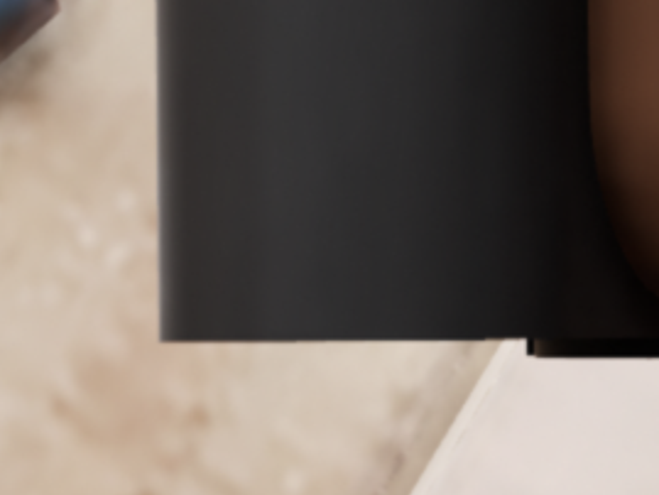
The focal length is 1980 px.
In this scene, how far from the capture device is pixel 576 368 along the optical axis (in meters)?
0.19

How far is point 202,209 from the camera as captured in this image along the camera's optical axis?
4.7 centimetres

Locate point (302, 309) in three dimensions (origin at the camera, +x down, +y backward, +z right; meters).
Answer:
(0.001, -0.045, -0.001)

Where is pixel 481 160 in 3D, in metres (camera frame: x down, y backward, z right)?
(-0.002, -0.045, 0.003)

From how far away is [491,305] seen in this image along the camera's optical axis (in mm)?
45

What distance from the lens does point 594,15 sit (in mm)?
48

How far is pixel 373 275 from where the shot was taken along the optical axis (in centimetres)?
4.5

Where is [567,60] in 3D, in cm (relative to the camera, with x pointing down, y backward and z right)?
(-0.4, -4.7, 0.6)

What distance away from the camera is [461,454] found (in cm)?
18.6

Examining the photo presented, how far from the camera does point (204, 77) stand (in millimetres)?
47

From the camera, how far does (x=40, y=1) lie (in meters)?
0.21

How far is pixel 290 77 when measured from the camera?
46mm
